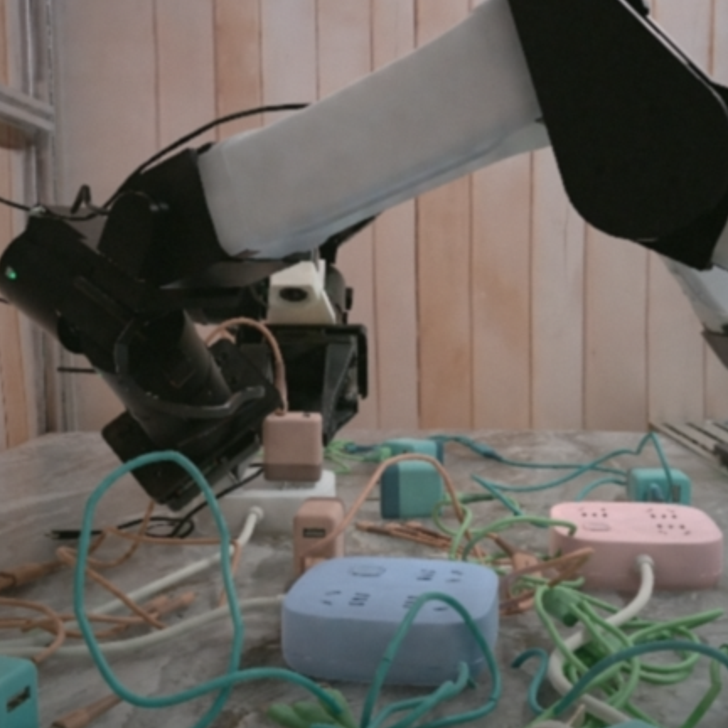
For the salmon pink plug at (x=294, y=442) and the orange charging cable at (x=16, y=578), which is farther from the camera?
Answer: Of the salmon pink plug at (x=294, y=442) and the orange charging cable at (x=16, y=578), the camera is farther from the salmon pink plug.
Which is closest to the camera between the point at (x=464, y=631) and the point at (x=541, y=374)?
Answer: Of the point at (x=464, y=631) and the point at (x=541, y=374), the shallower in depth is the point at (x=464, y=631).
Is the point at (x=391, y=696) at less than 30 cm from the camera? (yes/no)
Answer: no
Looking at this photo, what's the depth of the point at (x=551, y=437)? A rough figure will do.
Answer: The point at (x=551, y=437) is at a depth of 109 cm.
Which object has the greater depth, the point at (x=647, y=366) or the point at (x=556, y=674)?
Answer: Measured from the camera, the farther of the point at (x=647, y=366) and the point at (x=556, y=674) is the point at (x=647, y=366).
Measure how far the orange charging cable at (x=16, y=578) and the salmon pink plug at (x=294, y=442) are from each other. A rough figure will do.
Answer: The straight-line distance between the orange charging cable at (x=16, y=578) and the salmon pink plug at (x=294, y=442) is 21 cm.
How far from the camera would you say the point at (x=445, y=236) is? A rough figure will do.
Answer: Measured from the camera, the point at (x=445, y=236) is 121 cm away.
